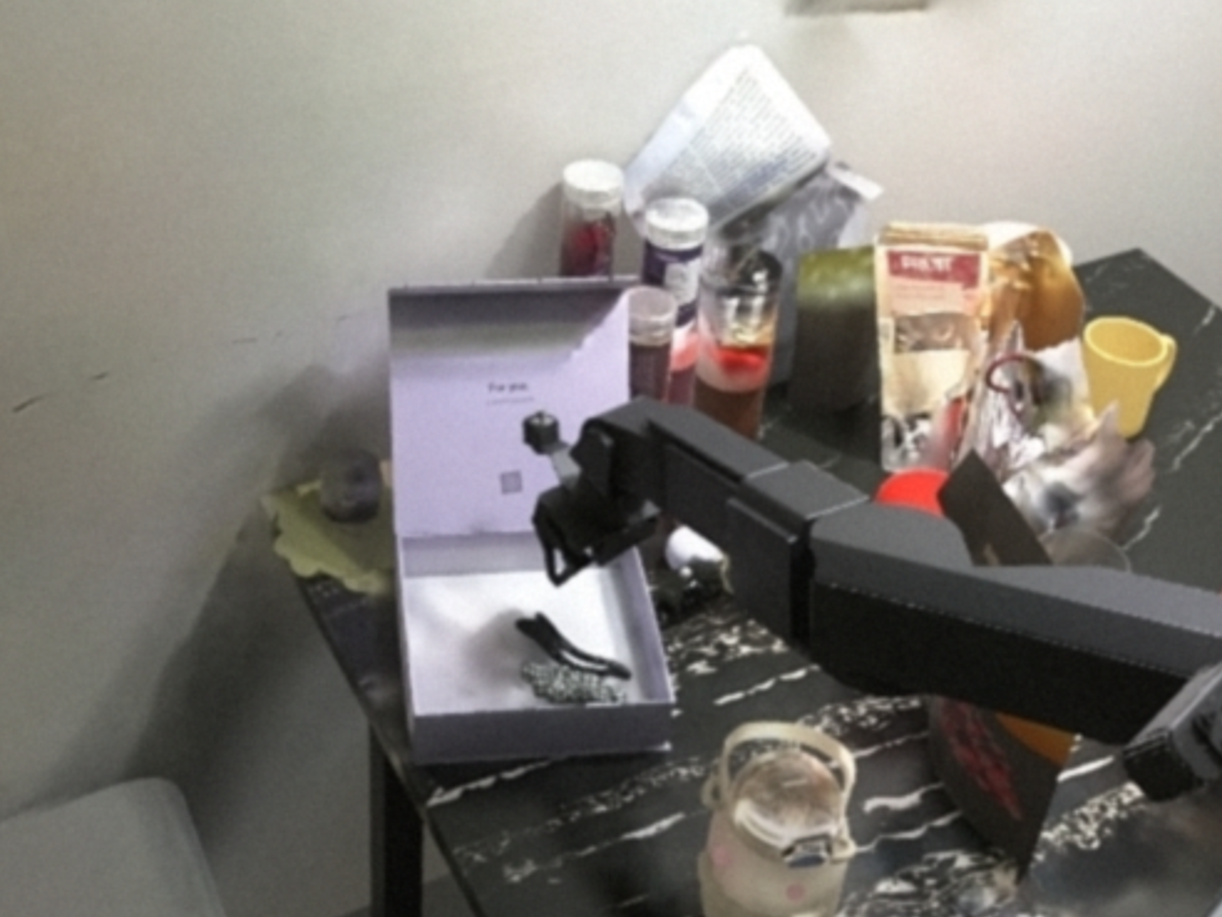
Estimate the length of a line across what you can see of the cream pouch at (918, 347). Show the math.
True size: about 10.8 cm
Edges: (879, 349), (985, 345)
Apparent size = sqrt((985 - 879)^2 + (349 - 345)^2) = 106 px
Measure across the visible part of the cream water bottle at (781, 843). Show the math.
True size: about 11.0 cm
Edges: (707, 843), (854, 843)
Apparent size = 854 - 707 = 147 px
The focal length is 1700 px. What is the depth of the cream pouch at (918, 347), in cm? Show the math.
Distance from the camera = focal length * true size / apparent size = 1700 * 10.8 / 106 = 173.2 cm
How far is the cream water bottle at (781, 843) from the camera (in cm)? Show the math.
Distance from the camera = focal length * true size / apparent size = 1700 * 11.0 / 147 = 127.2 cm
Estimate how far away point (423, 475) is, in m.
1.608
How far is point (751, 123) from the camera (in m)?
1.703
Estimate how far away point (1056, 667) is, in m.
1.056
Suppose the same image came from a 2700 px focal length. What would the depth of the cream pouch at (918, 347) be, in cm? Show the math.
Distance from the camera = focal length * true size / apparent size = 2700 * 10.8 / 106 = 275.1 cm
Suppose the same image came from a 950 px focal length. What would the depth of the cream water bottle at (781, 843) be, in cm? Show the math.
Distance from the camera = focal length * true size / apparent size = 950 * 11.0 / 147 = 71.1 cm
